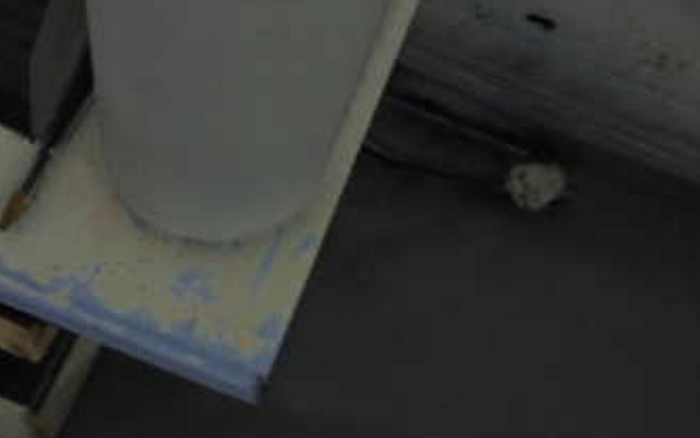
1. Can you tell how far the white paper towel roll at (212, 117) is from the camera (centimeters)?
33.9 cm
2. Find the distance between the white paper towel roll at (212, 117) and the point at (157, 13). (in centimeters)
5.5 cm
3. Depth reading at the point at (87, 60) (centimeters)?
46.9 cm
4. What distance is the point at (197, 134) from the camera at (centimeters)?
35.2 cm
